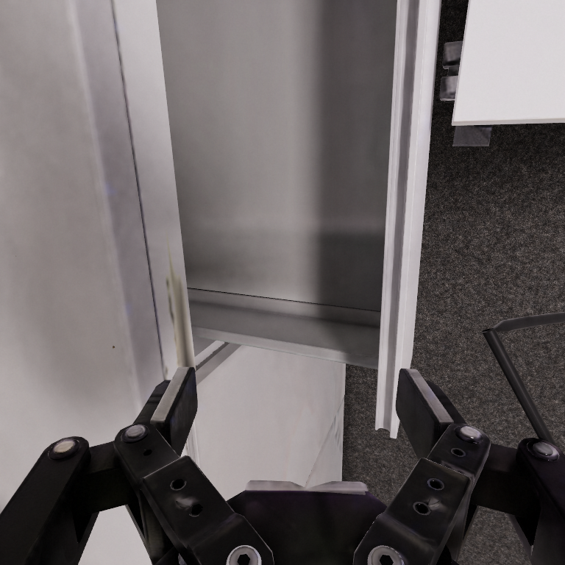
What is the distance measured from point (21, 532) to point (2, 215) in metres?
0.298

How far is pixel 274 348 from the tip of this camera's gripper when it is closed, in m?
0.228

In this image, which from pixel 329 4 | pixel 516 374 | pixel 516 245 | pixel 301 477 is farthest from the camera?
pixel 516 245

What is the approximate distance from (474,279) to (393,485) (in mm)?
795

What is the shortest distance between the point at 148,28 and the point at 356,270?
291 millimetres

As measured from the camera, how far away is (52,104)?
246 mm

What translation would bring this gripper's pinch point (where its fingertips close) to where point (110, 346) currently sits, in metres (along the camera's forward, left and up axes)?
(0.126, 0.143, -0.010)

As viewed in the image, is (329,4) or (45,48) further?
(329,4)

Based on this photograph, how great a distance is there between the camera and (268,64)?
376mm

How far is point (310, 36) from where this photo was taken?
354 mm

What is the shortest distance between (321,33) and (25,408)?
470 millimetres

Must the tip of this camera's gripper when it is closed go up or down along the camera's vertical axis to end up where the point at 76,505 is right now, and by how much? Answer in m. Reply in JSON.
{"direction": "down", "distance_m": 0.022}

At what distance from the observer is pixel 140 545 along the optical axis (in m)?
0.366

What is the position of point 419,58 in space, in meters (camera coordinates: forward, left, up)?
(0.218, -0.081, 0.132)

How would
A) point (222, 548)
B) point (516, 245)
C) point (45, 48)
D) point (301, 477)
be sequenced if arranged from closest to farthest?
point (222, 548) < point (45, 48) < point (301, 477) < point (516, 245)

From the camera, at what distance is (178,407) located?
130 mm

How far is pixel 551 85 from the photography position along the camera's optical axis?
26.2 centimetres

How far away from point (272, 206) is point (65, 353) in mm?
251

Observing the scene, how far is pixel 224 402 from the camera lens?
442 millimetres

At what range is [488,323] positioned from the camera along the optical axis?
1029 mm

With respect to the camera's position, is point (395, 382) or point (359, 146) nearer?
point (395, 382)

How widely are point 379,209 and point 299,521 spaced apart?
0.331 meters

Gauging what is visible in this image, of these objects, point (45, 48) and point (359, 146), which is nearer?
point (45, 48)

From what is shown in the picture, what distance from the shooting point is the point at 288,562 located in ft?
0.249

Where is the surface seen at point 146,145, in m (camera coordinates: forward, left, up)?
(0.316, 0.116, 0.117)

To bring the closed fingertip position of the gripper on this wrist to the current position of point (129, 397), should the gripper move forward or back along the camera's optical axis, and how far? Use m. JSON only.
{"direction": "forward", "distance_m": 0.136}

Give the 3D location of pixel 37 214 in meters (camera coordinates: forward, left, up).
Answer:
(0.284, 0.188, 0.052)
